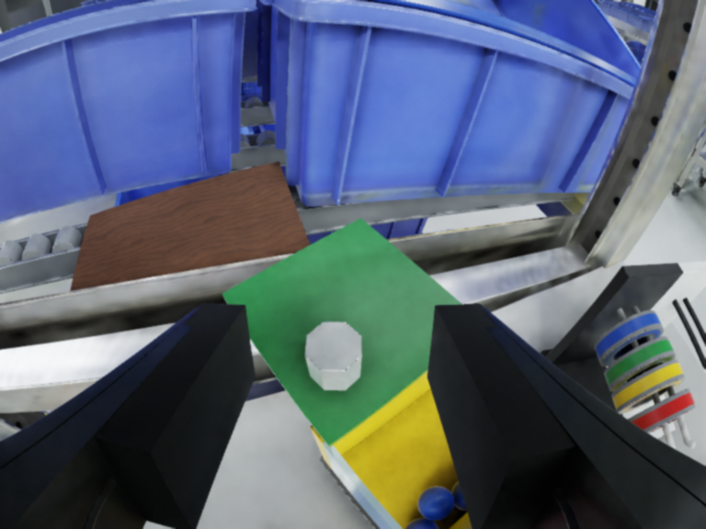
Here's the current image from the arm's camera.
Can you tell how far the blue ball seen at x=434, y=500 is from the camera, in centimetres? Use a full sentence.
Measured from the camera, the blue ball seen at x=434, y=500 is 13.3 cm away.
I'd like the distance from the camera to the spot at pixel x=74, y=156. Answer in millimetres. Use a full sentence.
The z-distance from the camera to the spot at pixel x=74, y=156 is 226 mm.
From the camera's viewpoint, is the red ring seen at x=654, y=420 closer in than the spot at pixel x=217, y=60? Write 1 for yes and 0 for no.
1
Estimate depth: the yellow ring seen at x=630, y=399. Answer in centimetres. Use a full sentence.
Looking through the camera, the yellow ring seen at x=630, y=399 is about 13.4 cm away.
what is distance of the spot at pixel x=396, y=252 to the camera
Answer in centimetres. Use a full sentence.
Relative to the camera, the spot at pixel x=396, y=252 sits at a depth of 16.7 cm.
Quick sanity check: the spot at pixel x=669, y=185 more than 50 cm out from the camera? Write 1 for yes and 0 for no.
0
